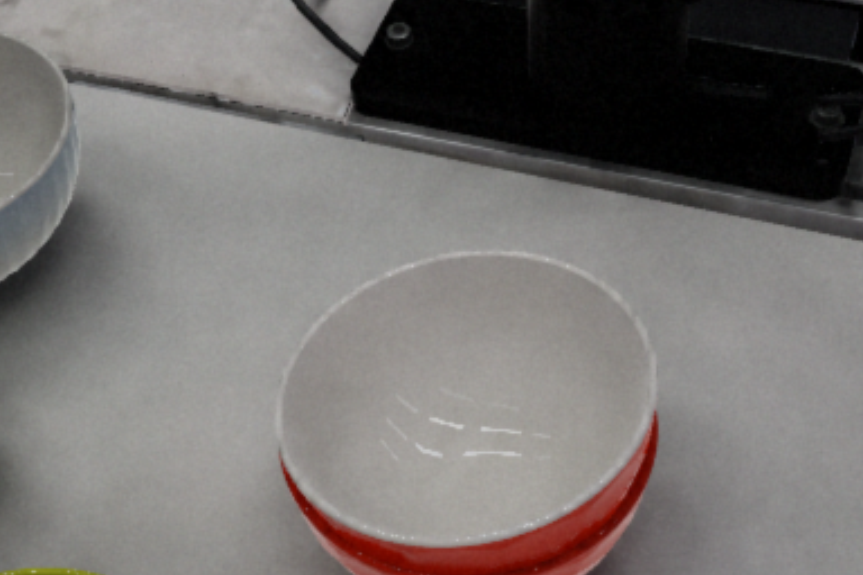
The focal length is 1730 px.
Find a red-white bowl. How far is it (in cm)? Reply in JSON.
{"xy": [500, 421], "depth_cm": 55.4}
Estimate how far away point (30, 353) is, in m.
0.627
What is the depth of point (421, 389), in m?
0.557
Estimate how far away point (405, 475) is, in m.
0.544
